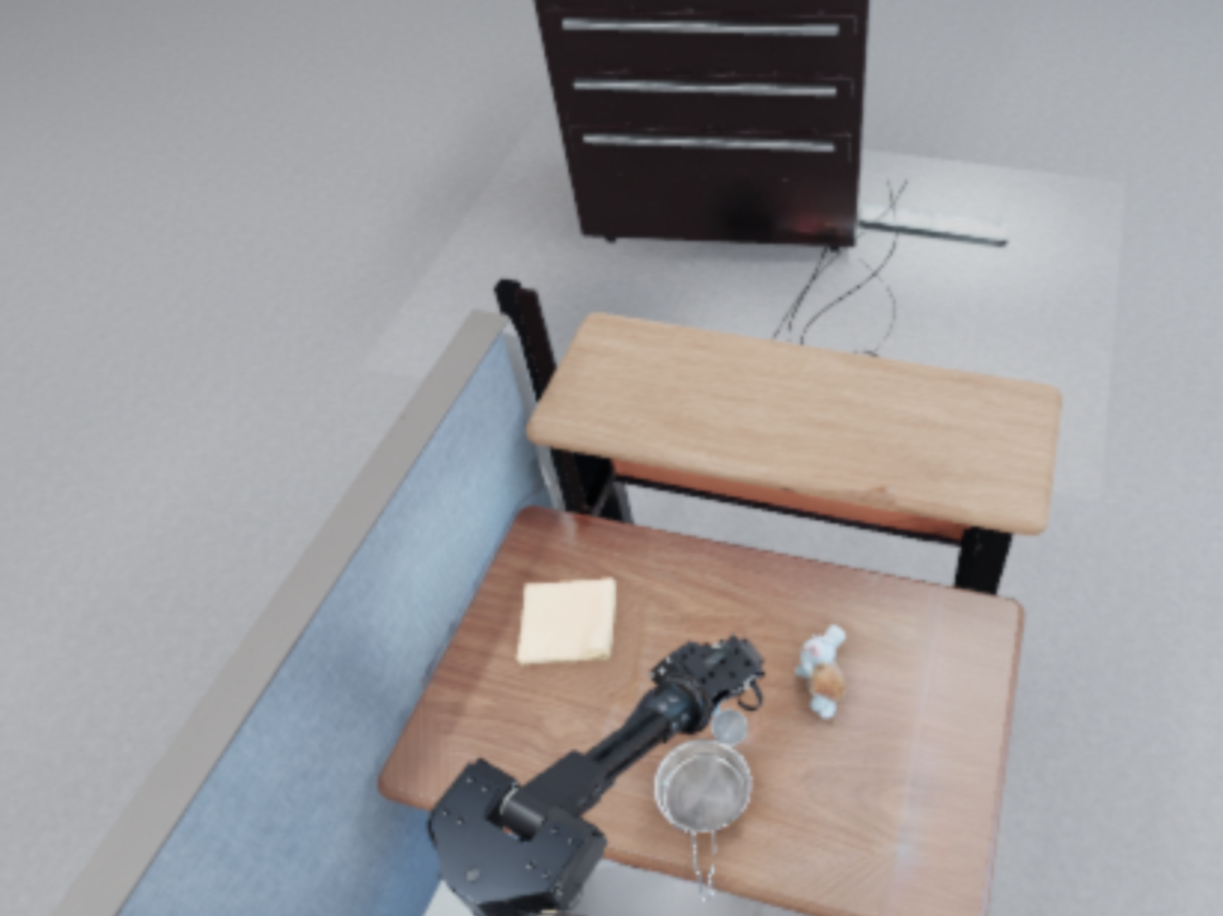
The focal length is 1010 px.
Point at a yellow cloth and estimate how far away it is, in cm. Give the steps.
Location: (581, 617)
Endpoints: (521, 623), (612, 623)
Size in pixels = 612 - 521 = 91 px
Actual size: about 10.5 cm
Depth = focal length * actual size / size in pixels = 1010 * 10.5 / 91 = 116.5 cm
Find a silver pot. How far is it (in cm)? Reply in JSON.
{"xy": [697, 771], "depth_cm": 105.7}
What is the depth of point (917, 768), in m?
1.054
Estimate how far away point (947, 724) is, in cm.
108.3
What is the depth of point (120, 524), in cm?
208.2
